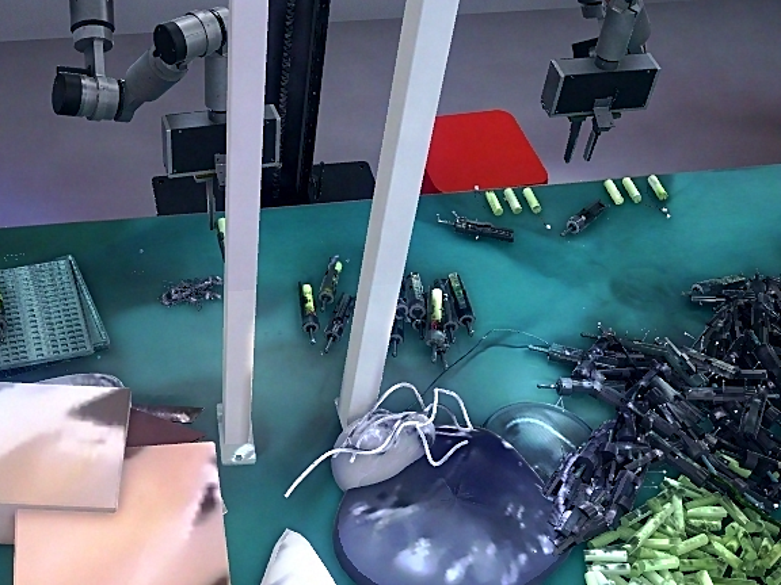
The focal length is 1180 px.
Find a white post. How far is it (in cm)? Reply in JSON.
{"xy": [406, 103], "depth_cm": 122.6}
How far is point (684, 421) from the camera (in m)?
1.642
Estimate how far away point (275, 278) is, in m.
1.847
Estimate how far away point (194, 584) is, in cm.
137.7
